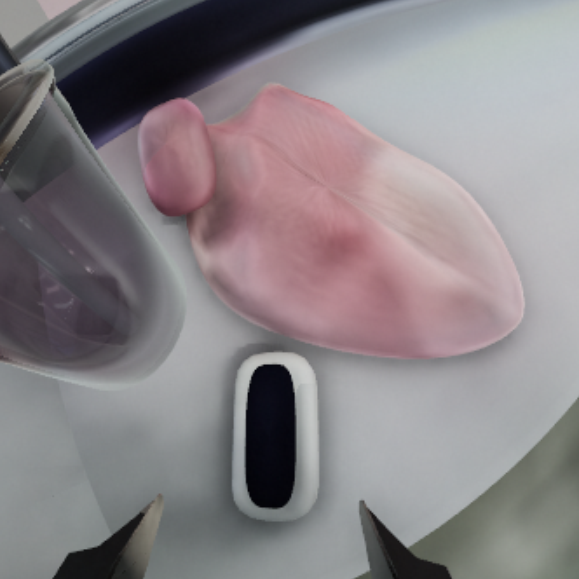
3D distance between the clear container located at column 30, row 236 and the spot at pixel column 452, row 281: 13.6 centimetres.
closer to viewer the clear container located at column 30, row 236 vs the spot at pixel column 374, row 321: The clear container located at column 30, row 236.
the spot at pixel column 499, row 449 depth estimate: 11.3 centimetres.
closer to camera (the spot at pixel column 197, row 182 vs the spot at pixel column 381, row 414): The spot at pixel column 381, row 414.
spatial distance the spot at pixel column 332, row 257 to the spot at pixel column 70, row 452: 15.3 centimetres.
depth offset the spot at pixel column 332, row 257 relative to the spot at pixel column 452, row 281: 2.0 centimetres.
direct distance the spot at pixel column 374, row 321–the spot at pixel column 499, row 449: 7.3 centimetres.
the spot at pixel column 70, row 452 z-depth: 13.7 centimetres.
